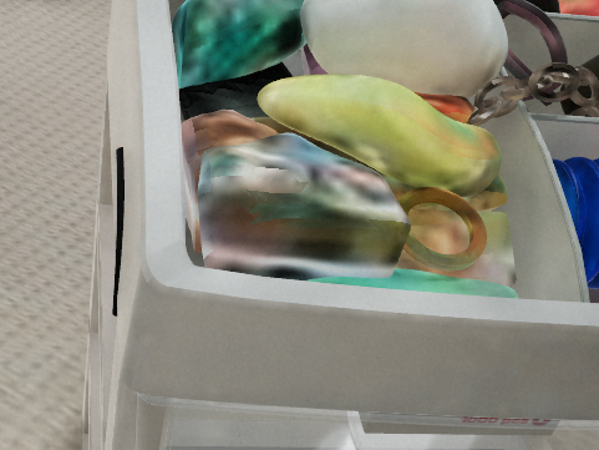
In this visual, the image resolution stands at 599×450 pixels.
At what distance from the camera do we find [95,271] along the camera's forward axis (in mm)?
326

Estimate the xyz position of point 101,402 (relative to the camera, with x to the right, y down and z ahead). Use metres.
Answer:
(-0.054, 0.048, 0.241)

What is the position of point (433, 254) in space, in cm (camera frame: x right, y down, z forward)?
(2.7, 0.6, 18.8)

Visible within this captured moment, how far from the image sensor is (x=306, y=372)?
17.8 cm

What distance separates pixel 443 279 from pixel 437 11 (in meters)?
0.057

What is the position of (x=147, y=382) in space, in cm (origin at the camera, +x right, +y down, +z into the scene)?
(-3.0, 3.1, 17.6)

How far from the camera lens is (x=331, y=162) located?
186mm

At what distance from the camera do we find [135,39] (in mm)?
200

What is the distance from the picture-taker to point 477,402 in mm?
189

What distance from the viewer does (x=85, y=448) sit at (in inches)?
14.58

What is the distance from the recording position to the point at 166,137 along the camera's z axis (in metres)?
0.179

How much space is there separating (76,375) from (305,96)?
0.252m

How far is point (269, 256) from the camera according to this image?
17.9cm

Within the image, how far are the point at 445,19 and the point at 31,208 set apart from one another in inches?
14.15

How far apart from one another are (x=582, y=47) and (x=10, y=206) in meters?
0.345

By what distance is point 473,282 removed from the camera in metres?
0.191

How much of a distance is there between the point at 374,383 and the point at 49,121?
450 mm

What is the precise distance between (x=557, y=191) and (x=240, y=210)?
2.81 inches
